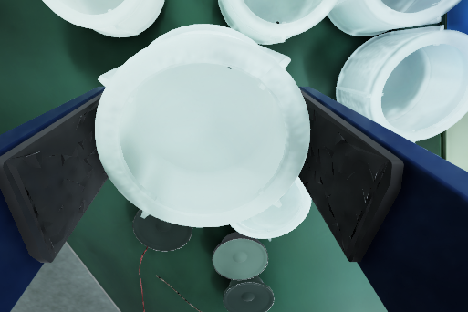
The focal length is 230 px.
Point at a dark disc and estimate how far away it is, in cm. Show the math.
Location: (238, 295)
Edges: (222, 301), (273, 293)
Size in the image = sqrt((273 - 222)^2 + (301 - 293)^2) = 52 px
Physical size: about 5.1 cm
Distance from the camera = focal length * physical size / size in the image = 230 * 5.1 / 52 = 22.6 cm
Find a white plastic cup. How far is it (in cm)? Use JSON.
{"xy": [176, 135], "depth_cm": 10.2}
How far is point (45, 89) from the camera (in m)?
0.177
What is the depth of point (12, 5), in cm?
15.7
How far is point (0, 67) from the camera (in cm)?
17.1
